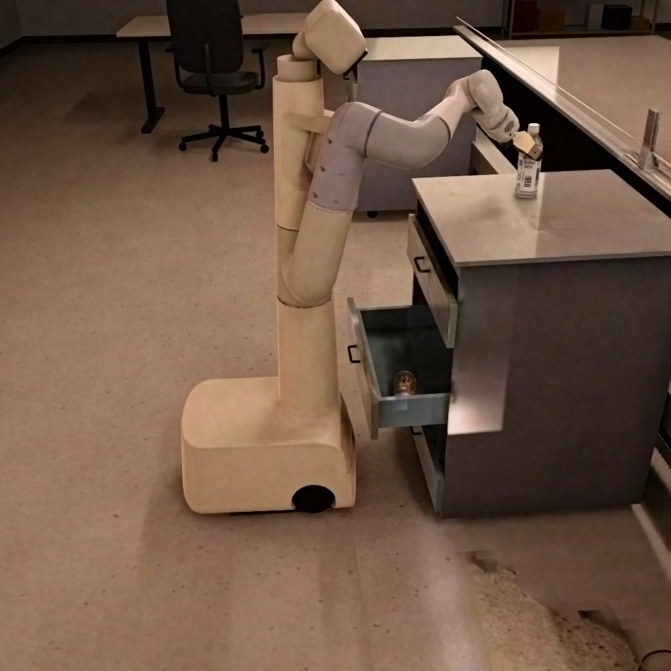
How far away does the point at <664, 206> sit from the point where this was shot? [metres] Reply in plain English.
I'd say 2.43 meters.
How far away does the point at <642, 626> sit from the point where this was shot? [metres] Reply in plain English.
I'd say 1.97 meters.
How far away does the point at <316, 497> sit from the point where this was shot? [metres] Reply in plain English.
I'd say 2.29 meters.
How far away does the point at <578, 439> sit from the point where this was shot? [metres] Reply in plain English.
I'd say 2.14 meters.
How far away does the point at <600, 601> sit from the point where this was shot? [metres] Reply in plain English.
I'd say 2.04 meters.
How far away does the point at <139, 542> sit from the point where this was shot? [metres] Reply in plain English.
I'd say 2.25 meters.
Quick one: depth of the point at <14, 558>? [metres] Reply in plain English.
I'd say 2.20 meters.
